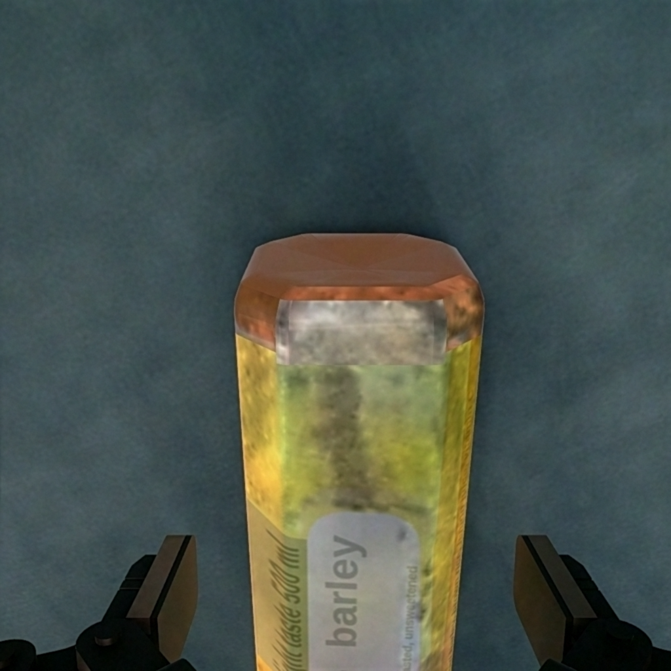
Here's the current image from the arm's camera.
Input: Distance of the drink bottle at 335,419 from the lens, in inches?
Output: 6.0 in
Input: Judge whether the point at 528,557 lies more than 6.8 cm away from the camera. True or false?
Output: true
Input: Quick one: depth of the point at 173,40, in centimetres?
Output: 18.0 cm
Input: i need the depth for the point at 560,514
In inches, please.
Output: 9.5 in
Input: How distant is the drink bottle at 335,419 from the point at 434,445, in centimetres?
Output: 2.5 cm
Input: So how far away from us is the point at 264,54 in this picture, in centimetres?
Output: 18.1 cm
